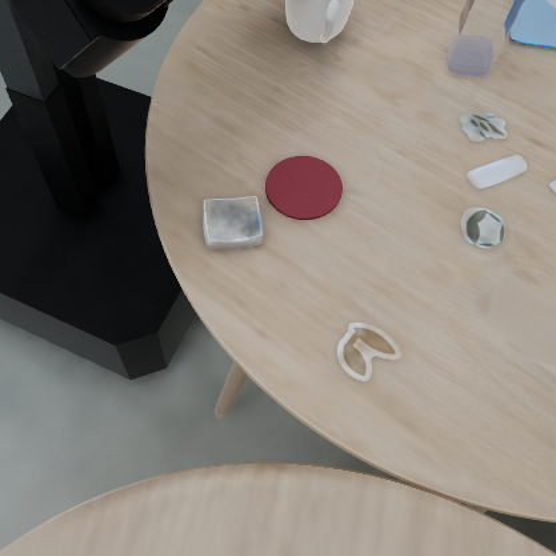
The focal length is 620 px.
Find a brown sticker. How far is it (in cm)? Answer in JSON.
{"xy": [374, 344], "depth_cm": 64.2}
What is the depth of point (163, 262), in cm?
130.8
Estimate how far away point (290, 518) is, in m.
0.576
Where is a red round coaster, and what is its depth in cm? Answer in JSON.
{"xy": [286, 191], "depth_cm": 72.4}
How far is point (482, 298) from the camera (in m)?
0.663
